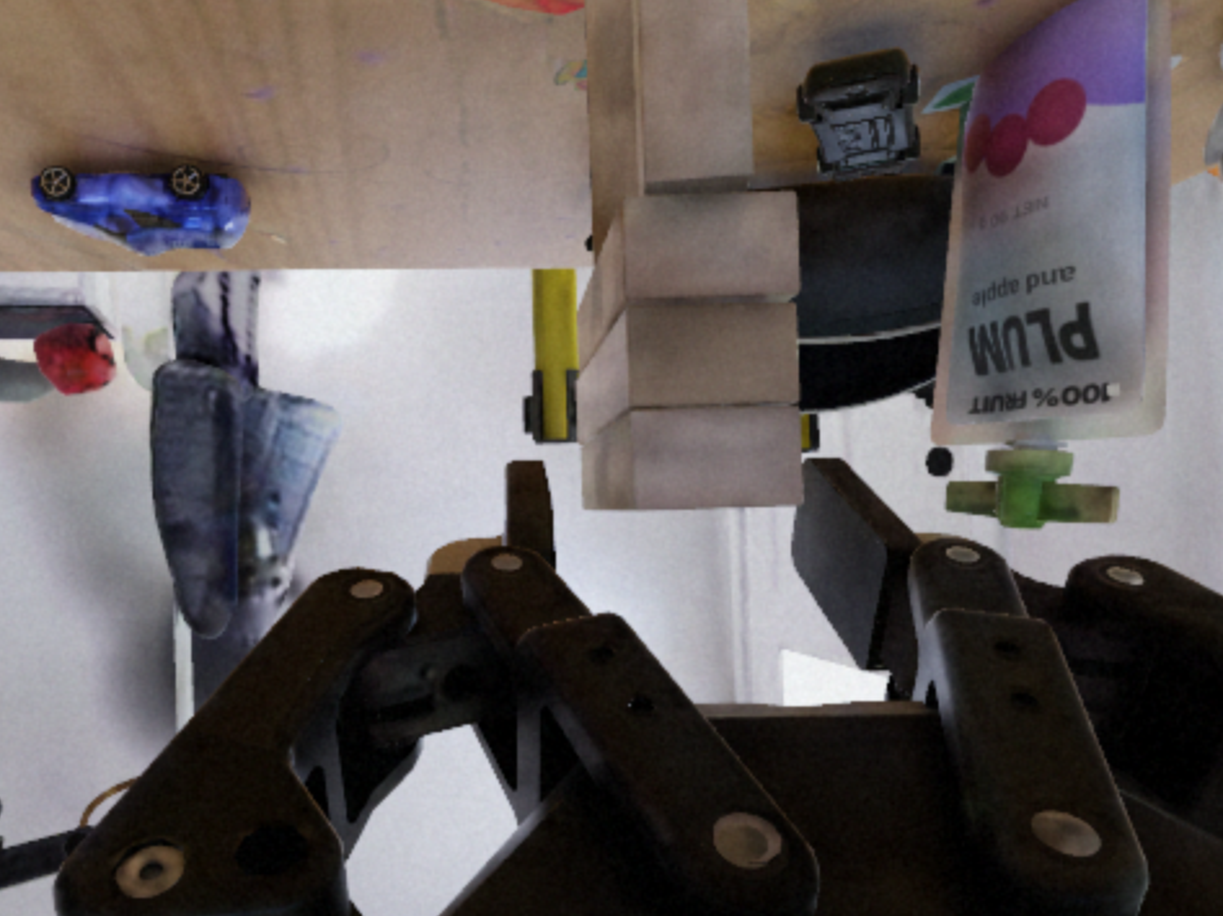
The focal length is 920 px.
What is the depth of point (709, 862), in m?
0.07
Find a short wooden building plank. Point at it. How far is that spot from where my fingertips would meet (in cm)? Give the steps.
Where the fingertips would meet: at (666, 502), depth ≈ 17.3 cm
Short wooden building plank: at (627, 368), depth ≈ 13.3 cm
Ahead = object depth - fingertip depth = 13.3 - 17.3 = -4.0 cm
Right of the fingertips ≈ -1.3 cm
Down from the fingertips ≈ -1.9 cm
Total distance = √(ahead² + right² + down²) = √((-4.0)² + (-1.3)² + (-1.9)²) = 4.6 cm
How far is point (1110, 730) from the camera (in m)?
0.12
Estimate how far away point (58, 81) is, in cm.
25.0
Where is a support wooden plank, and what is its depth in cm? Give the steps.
Location: (704, 40)
Opposite edges: (633, 48), (749, 44)
Apparent span = √((749 - 633)² + (48 - 44)²) = 116 px
True span ≈ 1.5 cm
Distance from the camera = focal length · true span / apparent span = 920 · 1.5 / 116 = 11.9 cm
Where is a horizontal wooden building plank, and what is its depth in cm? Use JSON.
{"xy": [699, 265], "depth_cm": 12.8}
